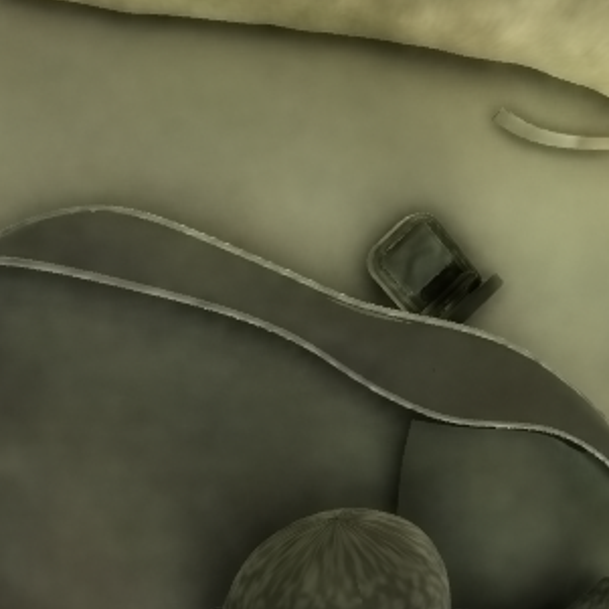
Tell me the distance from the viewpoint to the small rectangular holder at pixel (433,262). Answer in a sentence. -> The camera sees the small rectangular holder at pixel (433,262) at a depth of 0.183 m.
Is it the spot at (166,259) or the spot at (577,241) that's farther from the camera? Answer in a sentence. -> In terms of distance to the camera, between the spot at (166,259) and the spot at (577,241) the larger belongs to the spot at (577,241).
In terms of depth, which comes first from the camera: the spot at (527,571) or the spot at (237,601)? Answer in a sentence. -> Of the spot at (527,571) and the spot at (237,601), the lower depth value goes to the spot at (237,601).
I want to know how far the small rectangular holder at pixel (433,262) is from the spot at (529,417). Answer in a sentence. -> Measured point to point, the small rectangular holder at pixel (433,262) and the spot at (529,417) are 0.078 m apart.
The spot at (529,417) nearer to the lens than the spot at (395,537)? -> No
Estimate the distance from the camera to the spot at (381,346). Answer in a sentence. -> The camera is separated from the spot at (381,346) by 0.158 m.
